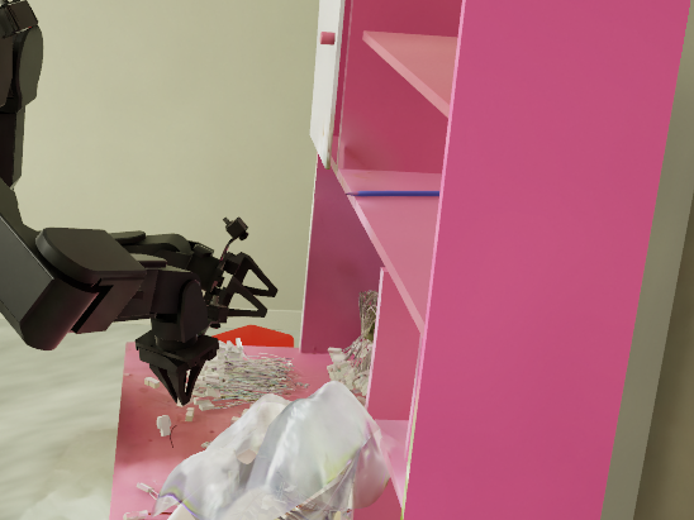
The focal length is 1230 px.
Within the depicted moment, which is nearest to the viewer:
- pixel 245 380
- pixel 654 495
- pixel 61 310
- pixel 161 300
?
pixel 61 310

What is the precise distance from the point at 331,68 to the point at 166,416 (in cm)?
55.1

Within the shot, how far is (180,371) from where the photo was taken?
5.462 feet

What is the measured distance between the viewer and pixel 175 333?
164.0cm

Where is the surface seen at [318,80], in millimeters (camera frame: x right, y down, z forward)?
(-44, -279, 1916)

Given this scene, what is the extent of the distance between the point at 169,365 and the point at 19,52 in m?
0.537

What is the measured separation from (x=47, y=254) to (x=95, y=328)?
156 millimetres

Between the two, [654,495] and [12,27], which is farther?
[654,495]

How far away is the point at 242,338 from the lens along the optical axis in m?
3.339

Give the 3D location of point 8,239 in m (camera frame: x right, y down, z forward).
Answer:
(-0.367, -0.022, 1.325)

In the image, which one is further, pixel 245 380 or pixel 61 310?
pixel 245 380

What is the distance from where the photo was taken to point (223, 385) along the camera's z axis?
1.857 meters

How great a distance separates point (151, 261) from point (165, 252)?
15.30 inches

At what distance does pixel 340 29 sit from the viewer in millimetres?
1716

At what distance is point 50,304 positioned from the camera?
1.307 metres

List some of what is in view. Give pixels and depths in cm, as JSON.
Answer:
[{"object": "large clear bag", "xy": [312, 447], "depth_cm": 125.7}, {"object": "cupboard door", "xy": [333, 8], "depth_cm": 176.9}]

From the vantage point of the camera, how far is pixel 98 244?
4.618 ft

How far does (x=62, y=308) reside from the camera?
1315mm
